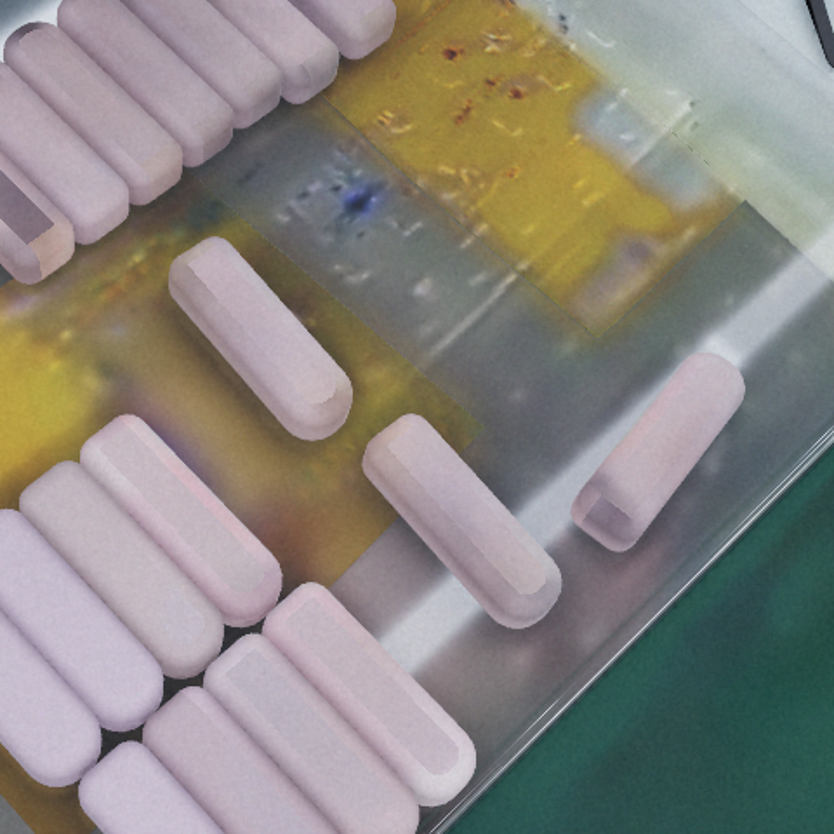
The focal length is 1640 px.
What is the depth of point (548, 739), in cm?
64.8
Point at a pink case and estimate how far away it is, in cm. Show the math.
Pixel: (487, 536)
Opposite edges: (380, 432), (545, 614)
Span in the image = sqrt((545 - 380)^2 + (614 - 432)^2) = 246 px
True span: about 9.6 cm
Distance from the camera = focal length * true span / span in the image = 1640 * 9.6 / 246 = 64.0 cm
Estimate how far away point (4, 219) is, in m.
0.671
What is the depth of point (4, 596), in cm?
60.6
